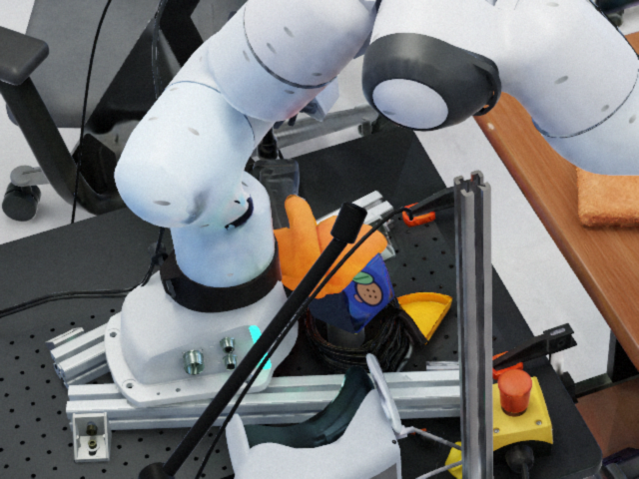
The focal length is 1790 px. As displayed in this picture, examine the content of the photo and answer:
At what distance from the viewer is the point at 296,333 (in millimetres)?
2067

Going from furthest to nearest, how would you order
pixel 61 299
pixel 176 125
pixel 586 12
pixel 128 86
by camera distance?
pixel 128 86
pixel 61 299
pixel 176 125
pixel 586 12

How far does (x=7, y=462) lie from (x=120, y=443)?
5.09 inches

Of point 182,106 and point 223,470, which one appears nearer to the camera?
point 182,106

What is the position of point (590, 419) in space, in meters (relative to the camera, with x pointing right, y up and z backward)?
(0.431, -0.286, -2.850)

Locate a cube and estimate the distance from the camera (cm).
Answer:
[357,307], 201.4 cm

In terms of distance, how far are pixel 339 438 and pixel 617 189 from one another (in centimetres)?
53.2

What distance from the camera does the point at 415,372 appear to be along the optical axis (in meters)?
2.037

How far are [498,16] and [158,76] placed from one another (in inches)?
17.56

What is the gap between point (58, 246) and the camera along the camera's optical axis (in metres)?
2.279

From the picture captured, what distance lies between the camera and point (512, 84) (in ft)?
5.171

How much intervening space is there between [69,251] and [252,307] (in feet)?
1.274

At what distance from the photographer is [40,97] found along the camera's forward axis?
2.715m

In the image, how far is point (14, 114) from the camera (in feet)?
8.953

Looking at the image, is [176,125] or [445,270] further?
[445,270]

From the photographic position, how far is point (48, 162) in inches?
108.84

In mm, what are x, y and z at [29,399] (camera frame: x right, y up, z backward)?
(-339, -187, -2097)

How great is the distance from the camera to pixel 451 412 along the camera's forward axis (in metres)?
2.031
